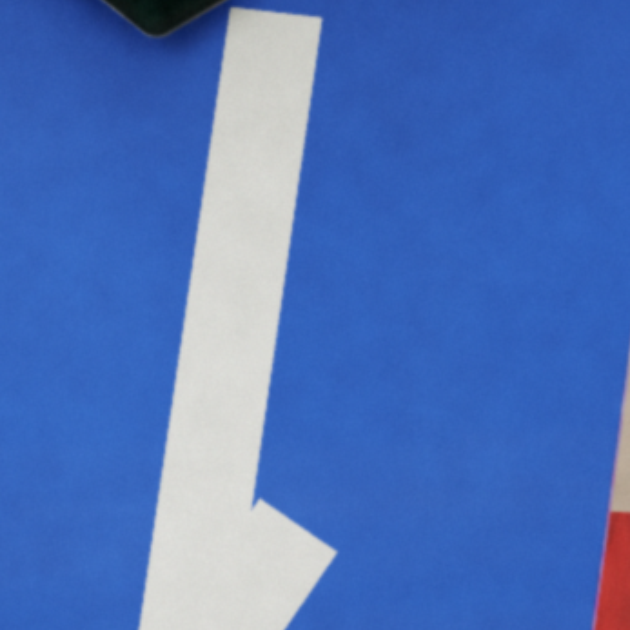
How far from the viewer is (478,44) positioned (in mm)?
545

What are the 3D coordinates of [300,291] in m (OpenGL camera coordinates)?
(-0.002, 0.003, -0.544)

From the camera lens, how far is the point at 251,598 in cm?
54.0

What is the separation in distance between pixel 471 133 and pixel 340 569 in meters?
0.059

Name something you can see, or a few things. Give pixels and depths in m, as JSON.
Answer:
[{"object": "blue plate", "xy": [320, 226], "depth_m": 0.545}]

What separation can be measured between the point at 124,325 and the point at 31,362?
13 millimetres

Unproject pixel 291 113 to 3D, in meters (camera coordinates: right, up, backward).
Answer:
(-0.003, 0.026, -0.547)

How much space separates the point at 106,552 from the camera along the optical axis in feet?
1.784

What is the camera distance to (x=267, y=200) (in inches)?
21.51

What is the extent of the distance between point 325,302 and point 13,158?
4.6cm

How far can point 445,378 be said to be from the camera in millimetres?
540

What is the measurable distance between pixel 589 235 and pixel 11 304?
0.076 m

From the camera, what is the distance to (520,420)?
0.538 m

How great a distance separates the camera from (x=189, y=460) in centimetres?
54.4

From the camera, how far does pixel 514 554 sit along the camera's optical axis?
53.6 cm
